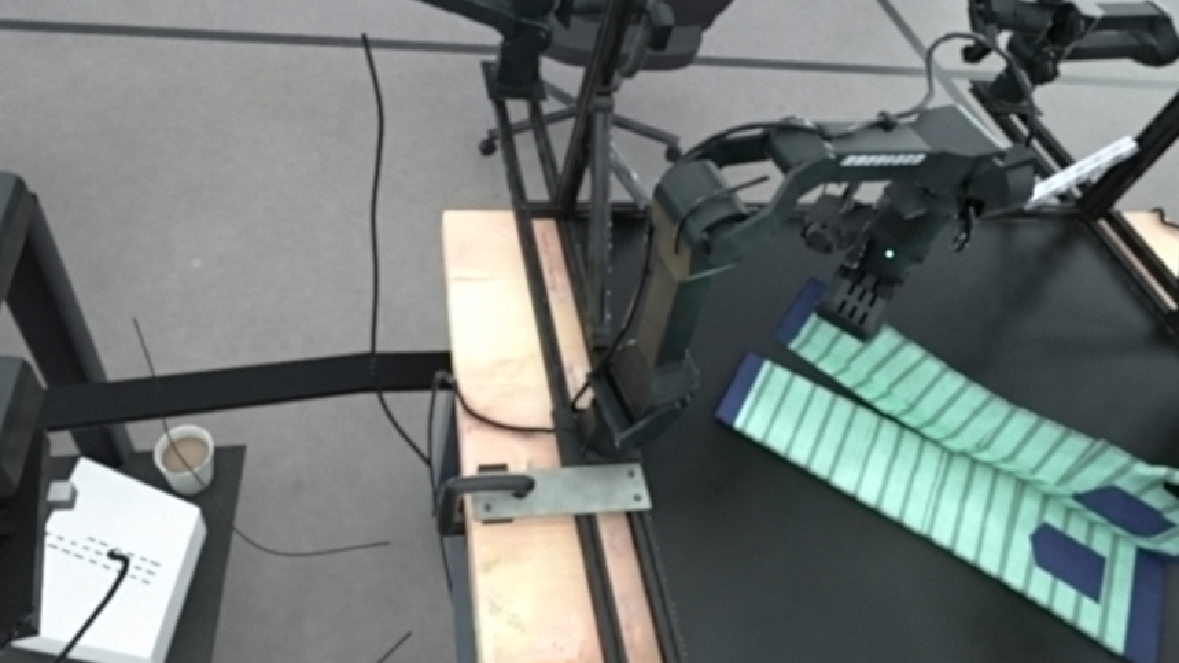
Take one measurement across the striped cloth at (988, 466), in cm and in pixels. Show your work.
Actual size ≈ 17.4 cm
Opposite edges: (941, 546), (1022, 409)
Size in pixels = √((1022 − 941)² + (546 − 409)²) = 159 px
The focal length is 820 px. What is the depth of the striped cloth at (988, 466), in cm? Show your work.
Depth = focal length × actual size ÷ size in pixels = 820 × 17.4 ÷ 159 = 89.7 cm
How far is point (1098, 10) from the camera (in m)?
1.391
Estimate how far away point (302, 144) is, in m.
2.409
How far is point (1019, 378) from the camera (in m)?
1.087
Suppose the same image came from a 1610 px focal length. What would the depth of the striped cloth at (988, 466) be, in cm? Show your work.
Depth = focal length × actual size ÷ size in pixels = 1610 × 17.4 ÷ 159 = 176.2 cm
